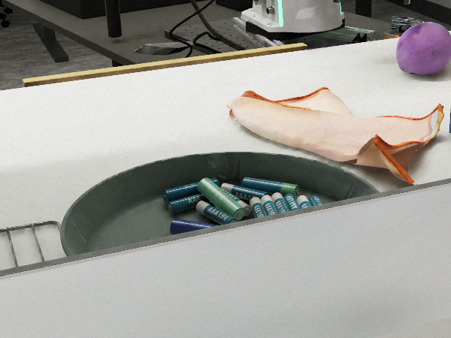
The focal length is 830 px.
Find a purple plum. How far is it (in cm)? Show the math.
Position in the image: (437, 49)
Opposite edges: (424, 22), (424, 74)
Span in pixels = 74 - 22 = 52 px
Actual span ~ 6.8 cm
Distance = focal length * actual span / span in pixels = 830 * 6.8 / 52 = 108.5 cm
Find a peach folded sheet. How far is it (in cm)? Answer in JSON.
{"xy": [329, 119], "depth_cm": 89.2}
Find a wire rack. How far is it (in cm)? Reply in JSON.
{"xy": [16, 227], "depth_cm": 69.3}
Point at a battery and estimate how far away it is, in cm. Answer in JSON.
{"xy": [238, 213], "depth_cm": 68.8}
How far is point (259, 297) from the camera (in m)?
0.50
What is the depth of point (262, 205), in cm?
70.3
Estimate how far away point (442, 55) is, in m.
1.05
